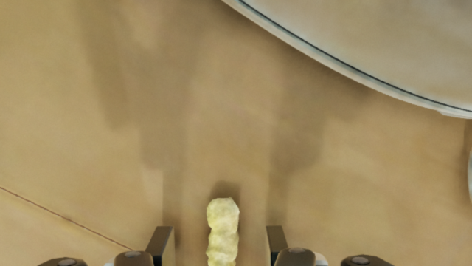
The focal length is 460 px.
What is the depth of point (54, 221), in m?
0.196
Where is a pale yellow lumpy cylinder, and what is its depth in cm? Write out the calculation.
Pixel: (224, 236)
Edges: (211, 231), (237, 231)
Apparent size = 237 − 211 = 26 px
Real size ≈ 1.1 cm
Depth = focal length × real size ÷ apparent size = 460 × 1.1 ÷ 26 = 19.5 cm
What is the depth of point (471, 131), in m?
0.194
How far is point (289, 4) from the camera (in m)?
0.127
